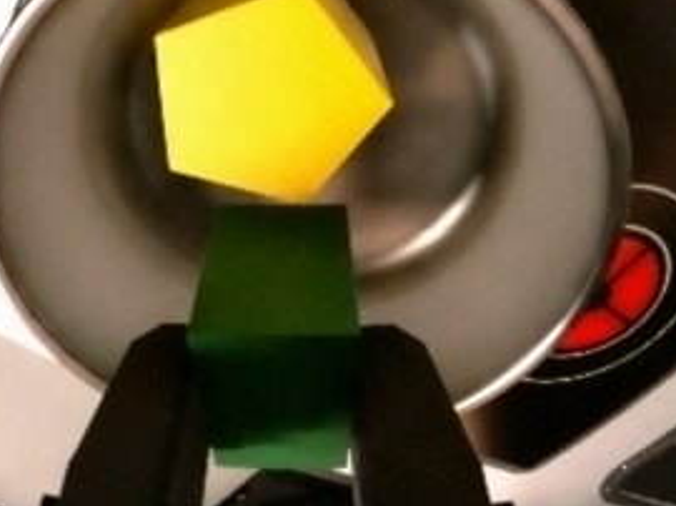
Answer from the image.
Could a parallel gripper set to 4 centimeters close around the green block at pixel (266, 344)? Write 1 for yes and 0 for no.
=> 1
how long is the thing, the green block at pixel (266, 344)
Give it in cm. Answer in a sentence.
=> Measured end to end, the green block at pixel (266, 344) is approximately 5.2 centimeters.
What's the distance between the green block at pixel (266, 344) and the yellow block at pixel (309, 78)? Give it in cm. Answer in a sentence.
=> The Euclidean distance from the green block at pixel (266, 344) to the yellow block at pixel (309, 78) measures 4.1 centimeters.
